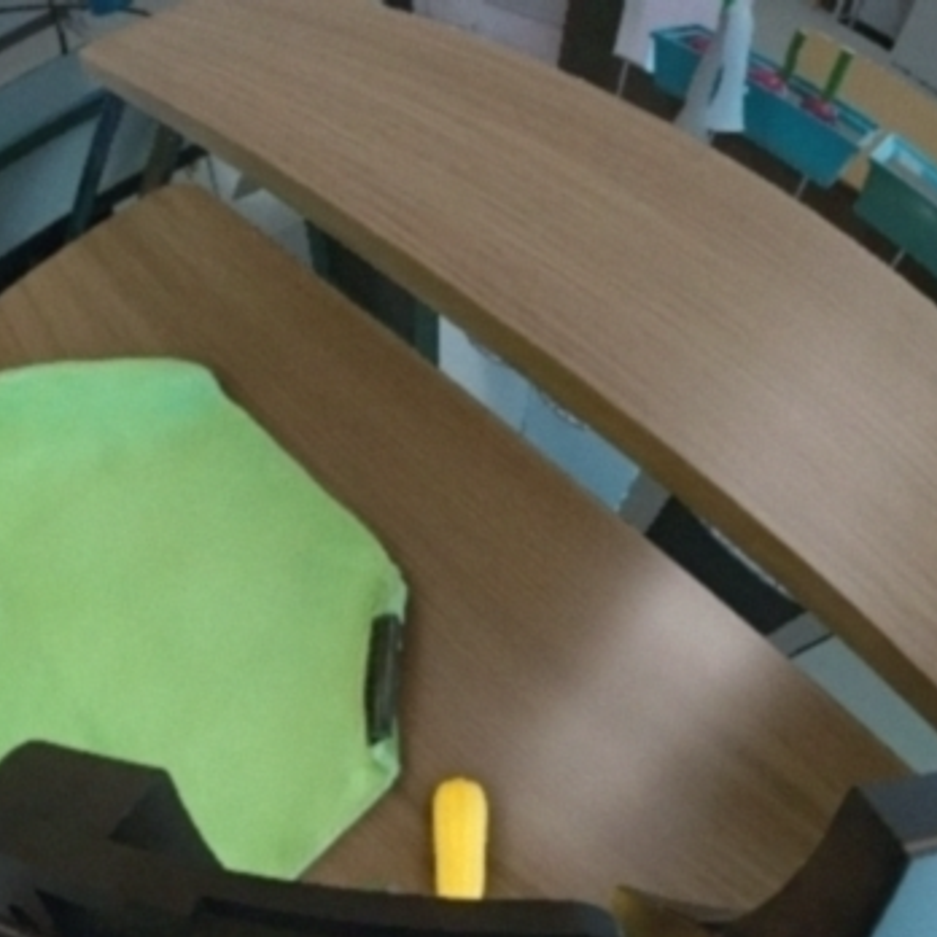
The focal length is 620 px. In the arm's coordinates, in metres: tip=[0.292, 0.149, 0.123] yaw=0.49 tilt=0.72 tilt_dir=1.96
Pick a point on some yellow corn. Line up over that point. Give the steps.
Yellow corn: at (464, 801)
Where the gripper would land: (490, 871)
Gap right in the picture: about -0.011 m
Gap up in the picture: about 0.026 m
Picture right, in the arm's axes = (cos(yaw), sin(yaw)) = (cos(0.49), sin(0.49)) = (0.882, 0.471)
Picture up, in the arm's axes = (-sin(yaw), cos(yaw)) = (-0.471, 0.882)
Move = gap right * picture right + gap up * picture up = -0.011 * (0.882, 0.471) + 0.026 * (-0.471, 0.882) = (-0.022, 0.018) m
Target = tip + move = (0.292, 0.149) + (-0.022, 0.018) = (0.270, 0.167) m
Distance to move = sqrt((-0.022)^2 + 0.018^2) = 0.028 m
Lined up to begin with (within 0.02 m)? 0.028 >= 0.02, so no
